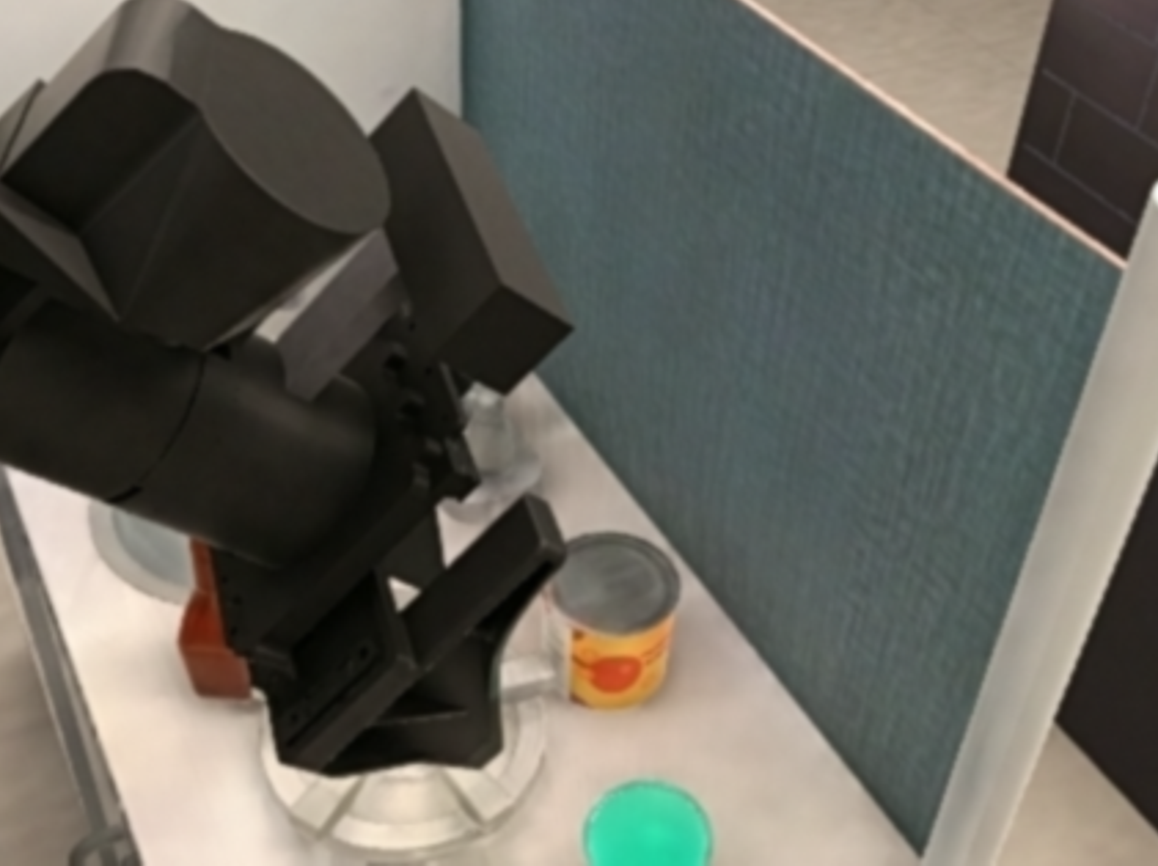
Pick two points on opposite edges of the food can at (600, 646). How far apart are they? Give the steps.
Real size ~ 8.2 cm
Endpoints: (588, 709), (622, 533)
Size in pixels = sqrt((622 - 588)**2 + (709 - 533)**2) = 179 px
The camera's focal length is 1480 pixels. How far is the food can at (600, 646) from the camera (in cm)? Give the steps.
Distance from the camera = focal length * real size / size in pixels = 1480 * 8.2 / 179 = 67.8 cm
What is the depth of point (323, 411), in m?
0.39
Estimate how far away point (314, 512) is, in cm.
39.1
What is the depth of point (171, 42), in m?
0.31
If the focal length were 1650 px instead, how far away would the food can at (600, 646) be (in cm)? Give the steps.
Distance from the camera = focal length * real size / size in pixels = 1650 * 8.2 / 179 = 75.6 cm
